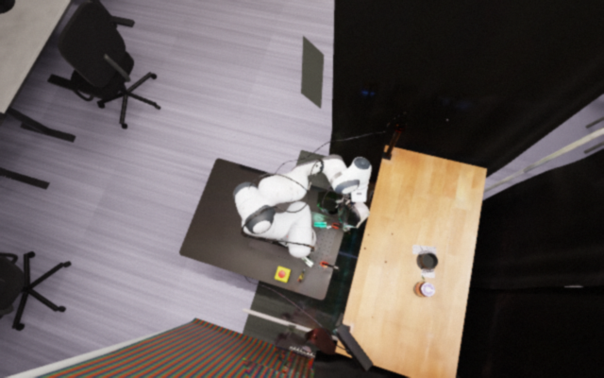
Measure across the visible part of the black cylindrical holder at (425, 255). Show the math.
Physical size ≈ 16.7 cm
Edge pixels: (425, 245), (425, 276)
Size in pixels = 276 - 245 = 31 px
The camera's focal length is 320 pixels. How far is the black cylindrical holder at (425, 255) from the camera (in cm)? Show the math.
Distance from the camera = focal length * physical size / size in pixels = 320 * 16.7 / 31 = 172.4 cm
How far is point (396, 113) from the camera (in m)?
1.661
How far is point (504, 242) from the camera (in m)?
1.978
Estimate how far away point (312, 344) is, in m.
2.462
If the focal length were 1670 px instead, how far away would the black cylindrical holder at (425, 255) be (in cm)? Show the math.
Distance from the camera = focal length * physical size / size in pixels = 1670 * 16.7 / 31 = 899.6 cm
